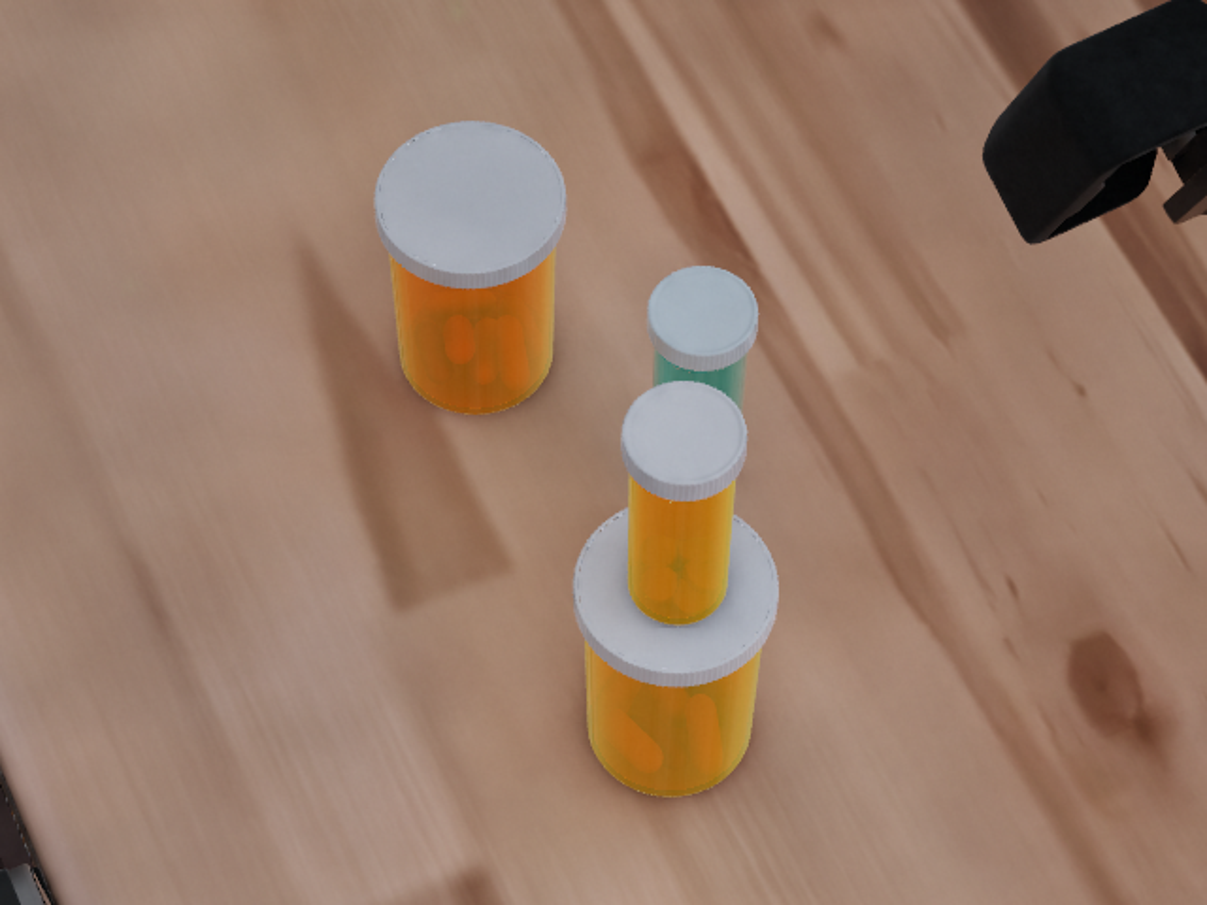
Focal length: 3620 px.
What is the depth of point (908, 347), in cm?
92.1
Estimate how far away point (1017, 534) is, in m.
0.892
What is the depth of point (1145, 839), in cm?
84.6
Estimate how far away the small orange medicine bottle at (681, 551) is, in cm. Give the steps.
Real size ≈ 2.2 cm
Endpoints: (628, 549), (729, 554)
Size in the image = √((729 - 628)² + (554 - 549)²) = 101 px
Depth = focal length · real size / size in the image = 3620 · 2.2 / 101 = 78.9 cm
